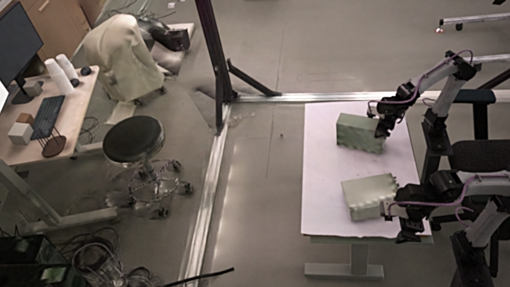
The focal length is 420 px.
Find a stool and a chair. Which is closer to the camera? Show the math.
Stool: at (123, 141), depth ~ 233.9 cm
Chair: at (128, 68), depth ~ 316.4 cm
Depths: 233.9 < 316.4
Closer: stool
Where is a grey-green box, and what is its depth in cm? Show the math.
Pixel: (365, 194)
Opposite edges: (368, 176), (375, 217)
Apparent size = sqrt((375 - 368)**2 + (217 - 176)**2) = 42 px
Real size ~ 17.0 cm
Depth = focal length * real size / apparent size = 420 * 17.0 / 42 = 170.0 cm
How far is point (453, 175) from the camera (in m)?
1.208
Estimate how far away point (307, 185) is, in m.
1.898
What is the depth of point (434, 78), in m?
1.693
